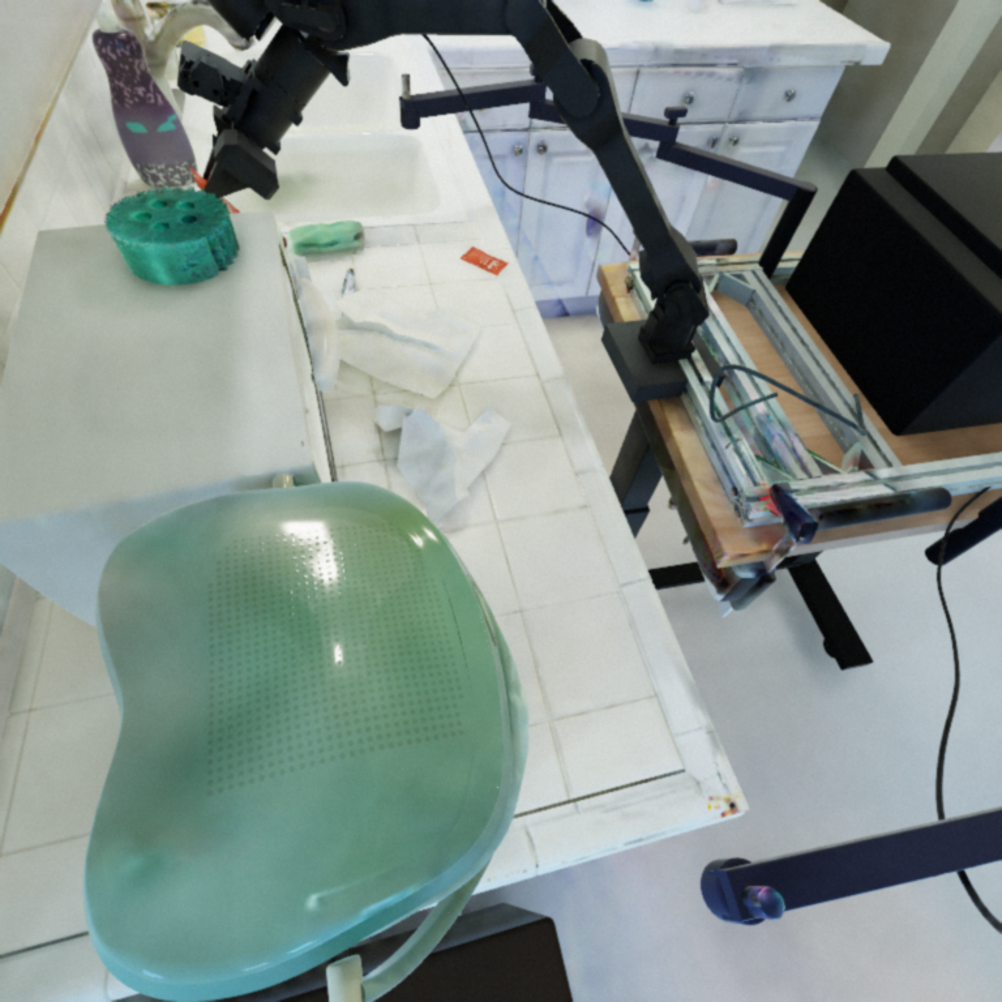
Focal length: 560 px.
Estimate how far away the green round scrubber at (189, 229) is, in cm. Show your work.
Real size ≈ 9.8 cm
Endpoints: (120, 250), (230, 218)
Size in the image = √((230 - 120)² + (250 - 218)²) = 115 px
Distance = focal length × real size / size in the image = 560 × 9.8 / 115 = 47.7 cm
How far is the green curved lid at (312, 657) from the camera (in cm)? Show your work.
Real size ≈ 25.6 cm
Endpoints: (298, 974), (321, 482)
Size in the image = √((321 - 298)² + (974 - 482)²) = 493 px
Distance = focal length × real size / size in the image = 560 × 25.6 / 493 = 29.1 cm
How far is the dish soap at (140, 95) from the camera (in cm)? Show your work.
Real size ≈ 8.2 cm
Endpoints: (112, 109), (159, 86)
Size in the image = √((159 - 112)² + (109 - 86)²) = 52 px
Distance = focal length × real size / size in the image = 560 × 8.2 / 52 = 88.3 cm
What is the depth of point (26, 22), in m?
0.098
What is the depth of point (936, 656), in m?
1.567
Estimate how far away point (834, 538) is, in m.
0.728
